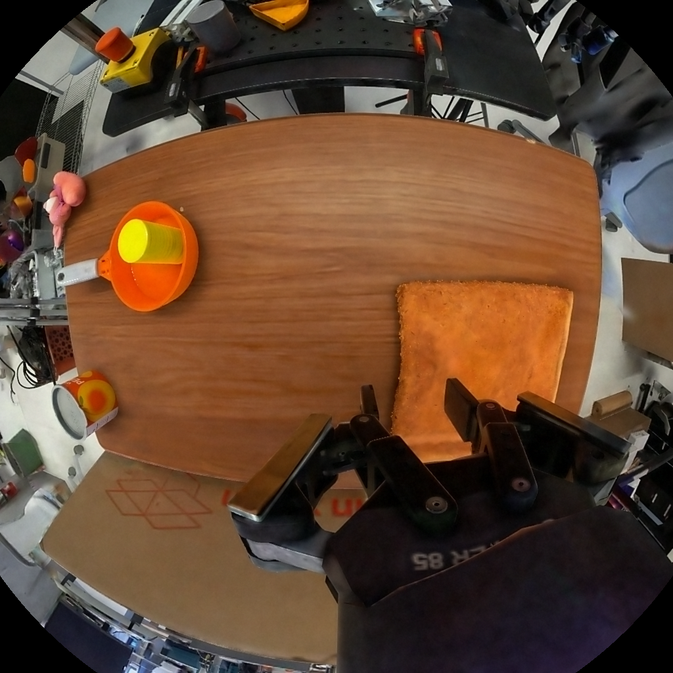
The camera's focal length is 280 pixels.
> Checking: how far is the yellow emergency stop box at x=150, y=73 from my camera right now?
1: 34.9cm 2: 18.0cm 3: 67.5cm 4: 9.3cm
2
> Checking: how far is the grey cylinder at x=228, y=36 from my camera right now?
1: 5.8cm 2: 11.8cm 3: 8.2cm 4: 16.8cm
4
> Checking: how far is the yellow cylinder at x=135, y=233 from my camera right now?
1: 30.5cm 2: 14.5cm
2
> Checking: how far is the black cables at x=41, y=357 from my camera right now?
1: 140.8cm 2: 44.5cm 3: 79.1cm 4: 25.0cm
3
